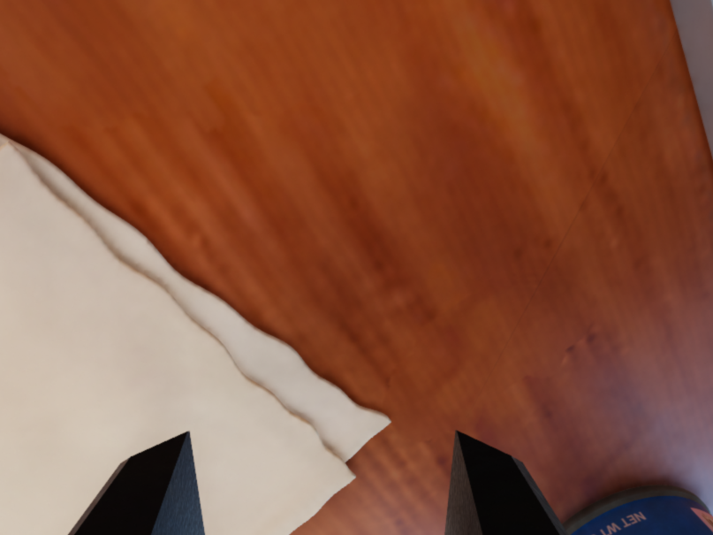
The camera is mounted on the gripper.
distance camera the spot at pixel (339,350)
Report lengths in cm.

Roughly 13.6 centimetres.

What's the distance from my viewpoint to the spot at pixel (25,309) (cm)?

Roughly 11.0 centimetres.

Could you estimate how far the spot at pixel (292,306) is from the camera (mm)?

Roughly 128 millimetres.

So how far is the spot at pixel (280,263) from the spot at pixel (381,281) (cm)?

Roughly 2.2 centimetres.

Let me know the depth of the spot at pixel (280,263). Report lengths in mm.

Roughly 123 millimetres.

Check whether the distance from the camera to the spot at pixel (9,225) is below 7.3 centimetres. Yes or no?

No.

